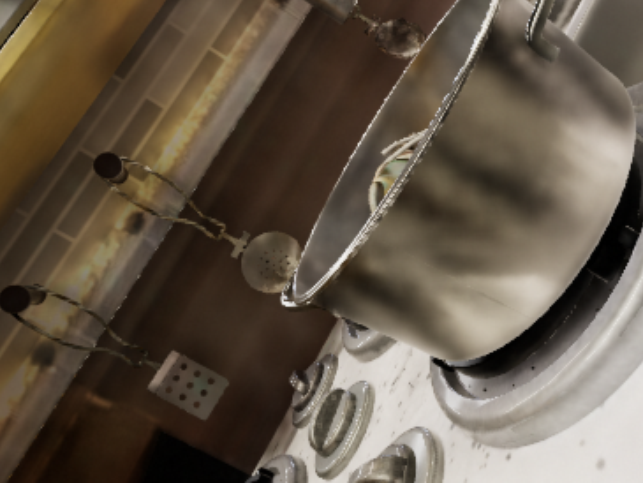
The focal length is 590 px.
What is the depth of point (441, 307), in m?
0.17
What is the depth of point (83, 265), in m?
0.40
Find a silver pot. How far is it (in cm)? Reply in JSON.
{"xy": [517, 87], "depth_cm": 15.3}
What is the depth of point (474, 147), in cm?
14.8
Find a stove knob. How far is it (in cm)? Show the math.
Location: (312, 379)
Endpoints: (292, 400), (318, 361)
Apparent size = √((318 - 292)² + (400 - 361)²) = 47 px
Actual size ≈ 3.2 cm
Depth = focal length × actual size / apparent size = 590 × 3.2 / 47 = 40.2 cm
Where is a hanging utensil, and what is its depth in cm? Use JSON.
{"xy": [265, 240], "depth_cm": 41.1}
